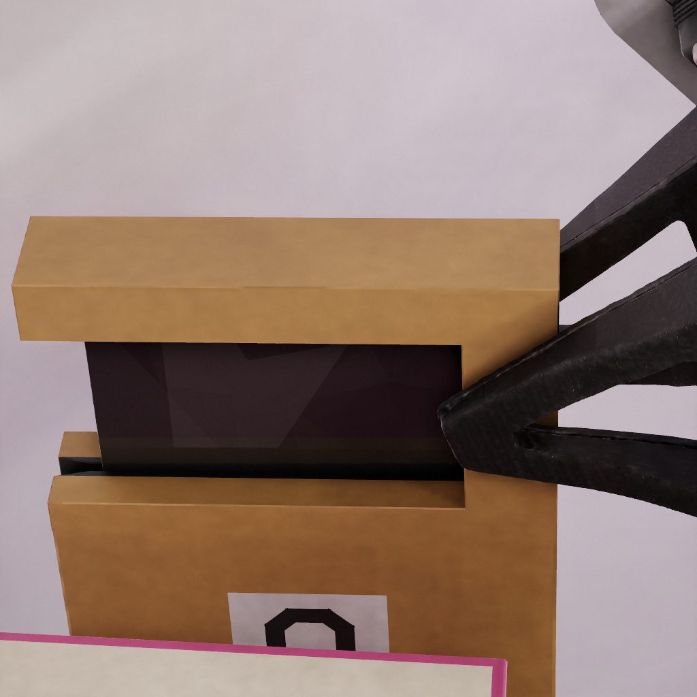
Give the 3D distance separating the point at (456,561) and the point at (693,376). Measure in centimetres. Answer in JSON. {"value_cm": 6.6}
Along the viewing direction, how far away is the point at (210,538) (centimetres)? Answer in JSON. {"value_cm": 56.1}
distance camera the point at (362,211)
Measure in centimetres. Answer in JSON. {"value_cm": 72.8}
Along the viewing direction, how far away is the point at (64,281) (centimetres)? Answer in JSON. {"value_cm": 51.9}
